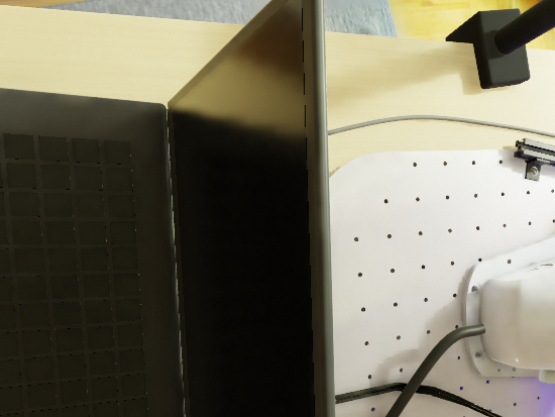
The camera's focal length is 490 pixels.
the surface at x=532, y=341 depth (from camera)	18.6 in
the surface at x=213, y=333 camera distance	12.6 in
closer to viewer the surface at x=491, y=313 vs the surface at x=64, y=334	the surface at x=64, y=334
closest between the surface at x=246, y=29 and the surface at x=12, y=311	the surface at x=246, y=29
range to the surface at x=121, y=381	15.4 in
